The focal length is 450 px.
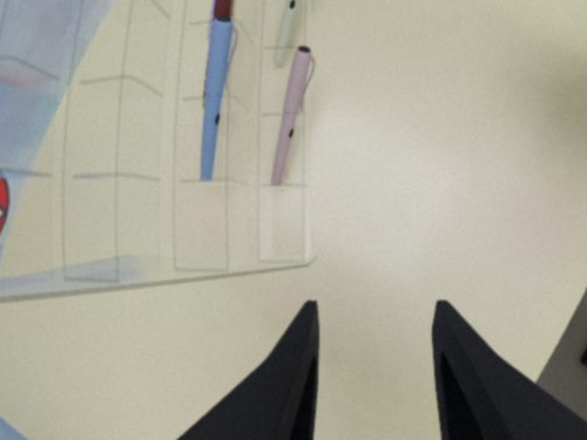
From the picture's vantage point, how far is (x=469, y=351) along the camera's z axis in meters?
0.088

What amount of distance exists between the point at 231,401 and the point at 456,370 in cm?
5.2

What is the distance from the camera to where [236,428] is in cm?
6.8

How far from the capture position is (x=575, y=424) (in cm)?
5.9

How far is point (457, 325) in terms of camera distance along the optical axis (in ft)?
0.331

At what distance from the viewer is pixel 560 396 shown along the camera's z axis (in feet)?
2.930

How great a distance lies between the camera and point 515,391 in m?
0.071

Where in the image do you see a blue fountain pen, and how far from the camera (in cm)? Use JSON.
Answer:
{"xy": [214, 92], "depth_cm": 29.5}

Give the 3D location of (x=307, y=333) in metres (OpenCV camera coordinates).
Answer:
(0.003, 0.027, 0.102)

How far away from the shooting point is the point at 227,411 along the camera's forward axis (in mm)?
73

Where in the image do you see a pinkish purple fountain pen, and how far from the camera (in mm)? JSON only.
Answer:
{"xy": [298, 63], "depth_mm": 322}

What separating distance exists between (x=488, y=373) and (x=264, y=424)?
0.045 m

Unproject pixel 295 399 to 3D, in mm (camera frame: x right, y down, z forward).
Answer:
(0, 36, 84)

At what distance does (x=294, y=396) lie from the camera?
0.273 ft
